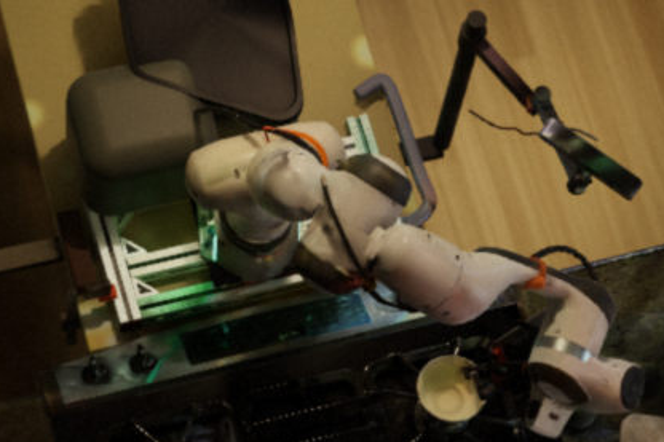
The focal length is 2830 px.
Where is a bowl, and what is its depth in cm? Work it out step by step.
Pixel: (447, 386)
Opposite edges: (441, 356), (457, 424)
Apparent size = √((457 - 441)² + (424 - 356)²) = 70 px
True size ≈ 11.2 cm
Distance = focal length · true size / apparent size = 2830 · 11.2 / 70 = 452.8 cm
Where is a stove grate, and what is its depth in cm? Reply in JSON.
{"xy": [356, 380], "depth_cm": 458.7}
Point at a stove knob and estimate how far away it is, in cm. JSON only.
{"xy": [141, 363], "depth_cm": 458.9}
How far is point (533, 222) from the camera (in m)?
5.755
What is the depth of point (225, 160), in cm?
437.8
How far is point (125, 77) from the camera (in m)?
4.632
